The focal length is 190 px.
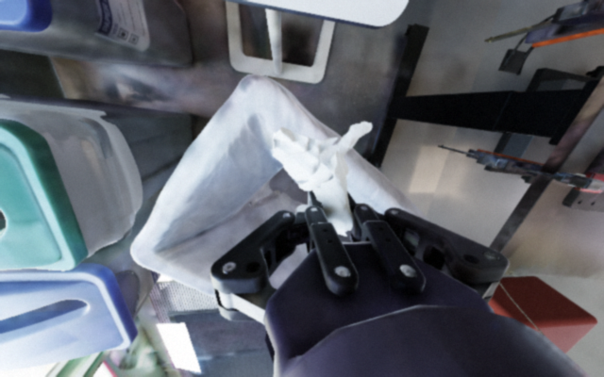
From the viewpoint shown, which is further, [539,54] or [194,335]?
[194,335]

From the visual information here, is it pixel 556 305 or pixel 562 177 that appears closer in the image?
pixel 562 177

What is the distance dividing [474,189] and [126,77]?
186.1 centimetres

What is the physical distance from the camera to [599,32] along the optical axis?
0.952 ft

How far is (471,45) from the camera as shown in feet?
2.79

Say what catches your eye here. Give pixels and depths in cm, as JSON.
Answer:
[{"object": "small side table", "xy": [327, 8], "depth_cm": 27.2}, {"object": "green lidded recycling bin", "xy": [109, 180], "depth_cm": 38.8}]

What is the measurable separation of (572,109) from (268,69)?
858mm

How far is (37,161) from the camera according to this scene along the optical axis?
29.0 cm

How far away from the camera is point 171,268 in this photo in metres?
0.27

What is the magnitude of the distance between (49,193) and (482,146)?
5.246 ft

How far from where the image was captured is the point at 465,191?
3.822 ft

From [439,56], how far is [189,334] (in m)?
2.34

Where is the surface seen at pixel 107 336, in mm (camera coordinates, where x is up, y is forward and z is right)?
(-372, 485, -491)

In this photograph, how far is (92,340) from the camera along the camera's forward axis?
476 mm

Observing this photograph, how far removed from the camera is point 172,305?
1349mm

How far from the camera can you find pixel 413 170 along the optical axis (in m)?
1.08

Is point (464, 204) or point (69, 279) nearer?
point (69, 279)

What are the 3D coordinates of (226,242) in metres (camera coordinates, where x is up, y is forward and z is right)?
(-0.094, 0.333, -0.130)
